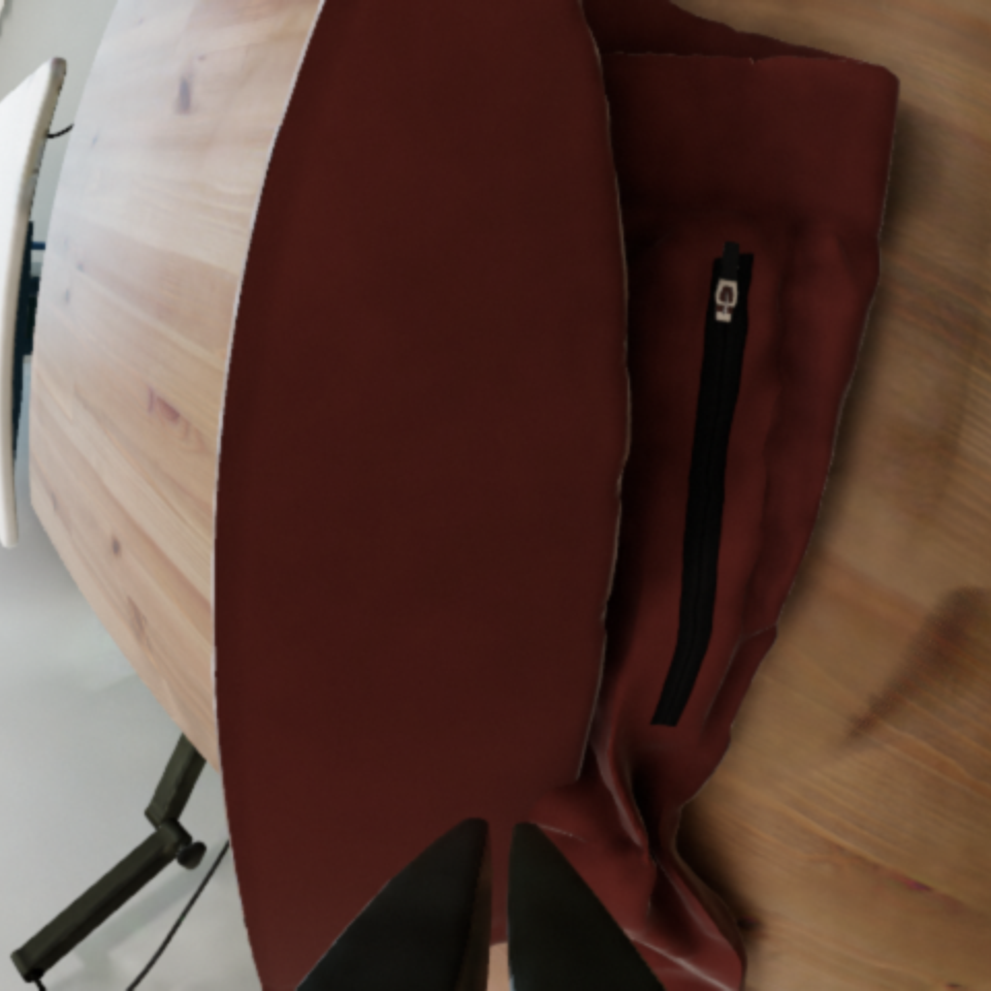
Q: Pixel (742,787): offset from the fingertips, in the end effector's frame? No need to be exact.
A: Measured from the fingertips in gripper coordinates, pixel (742,787) lies 0.08 m to the right, 0.06 m down and 0.10 m forward.
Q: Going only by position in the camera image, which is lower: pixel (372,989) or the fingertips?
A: In the camera image, pixel (372,989) appears lower than the fingertips.
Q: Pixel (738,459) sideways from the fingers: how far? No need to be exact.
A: The off-center distance of pixel (738,459) from the gripper centerline is 0.06 m to the right.
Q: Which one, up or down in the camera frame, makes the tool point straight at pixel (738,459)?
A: To aim directly at pixel (738,459), the end effector must shift, in its own camera frame, up.
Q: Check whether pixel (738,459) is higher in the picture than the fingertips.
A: Yes.
